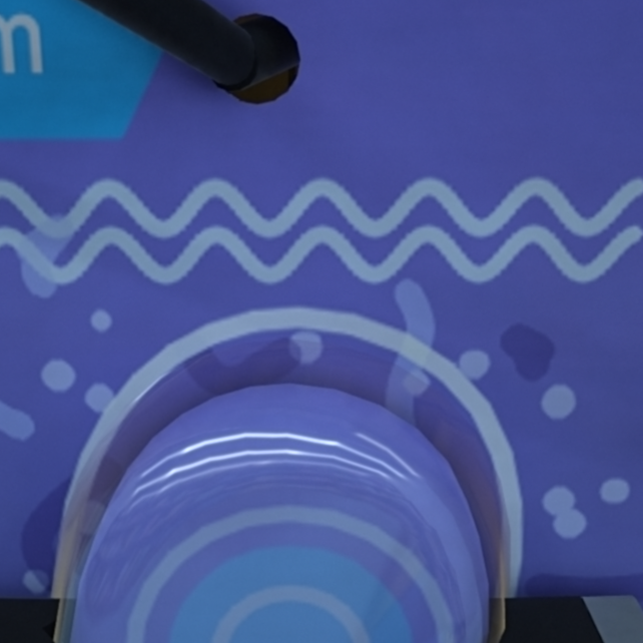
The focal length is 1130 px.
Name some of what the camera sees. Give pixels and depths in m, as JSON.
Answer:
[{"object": "black hook", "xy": [266, 40], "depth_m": 0.093}]

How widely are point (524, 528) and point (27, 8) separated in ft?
0.20

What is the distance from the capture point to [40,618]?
0.317 feet

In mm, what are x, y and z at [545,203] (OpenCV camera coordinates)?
(19, -10, 97)

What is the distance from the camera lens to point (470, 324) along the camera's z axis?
99 millimetres

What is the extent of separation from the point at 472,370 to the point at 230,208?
25 mm

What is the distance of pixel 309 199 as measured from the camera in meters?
0.10

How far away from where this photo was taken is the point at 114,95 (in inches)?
3.70

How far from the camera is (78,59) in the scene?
3.67 inches

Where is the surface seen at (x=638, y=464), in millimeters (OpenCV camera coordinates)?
(29, 13, 103)

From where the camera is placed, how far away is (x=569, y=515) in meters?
0.10

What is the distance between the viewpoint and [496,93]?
0.09 m

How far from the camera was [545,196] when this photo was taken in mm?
97
